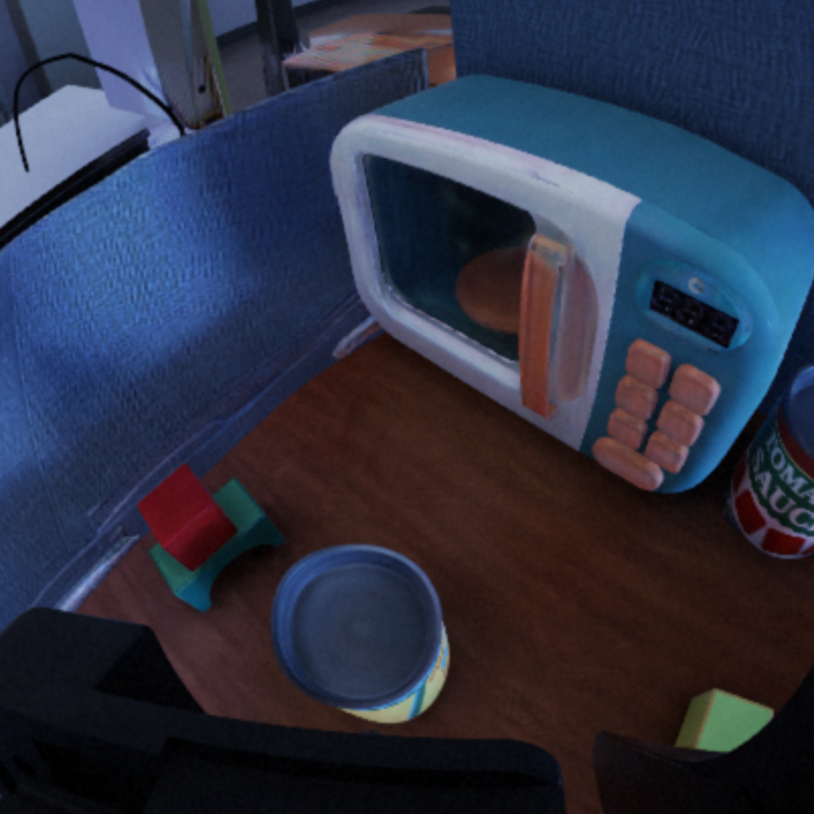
1. Does the green block at 246,539 lie left or right of the jaws?
left
2. What left-right shift would put the TCP in line with the red cube at 187,525?
left by 12.6 cm
3. Quick check: the point at 329,92 or the point at 537,632, which is closer to the claw?
the point at 537,632
4. How much should the end effector move right or left, up or down, and forward or back to get to the pineapple can at 353,596?
left by 5.3 cm, up by 0.3 cm and forward by 7.2 cm
5. How much further along its pointing direction must the tool tip go to reach the level of the green block at 246,539?
approx. 10.8 cm
6. How much farther forward along the approach axis is the red cube at 187,525 than the fingertips?
approx. 8.0 cm
